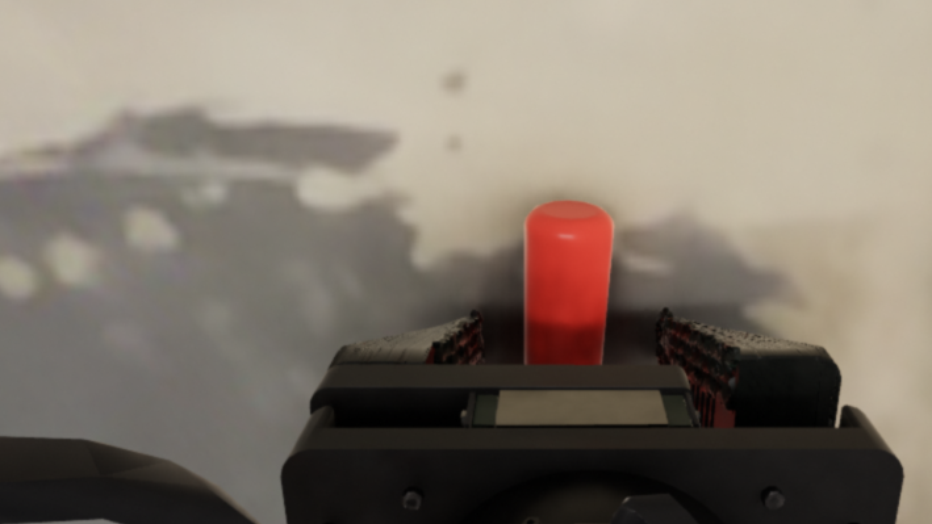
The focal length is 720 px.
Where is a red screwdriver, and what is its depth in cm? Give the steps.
Pixel: (571, 269)
Edge pixels: (524, 282), (608, 282)
Size in pixels = 608 - 524 = 84 px
Real size ≈ 2.3 cm
Depth = focal length × real size / size in pixels = 720 × 2.3 / 84 = 19.7 cm
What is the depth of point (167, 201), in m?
0.209
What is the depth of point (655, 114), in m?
0.203
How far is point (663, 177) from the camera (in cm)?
20.9
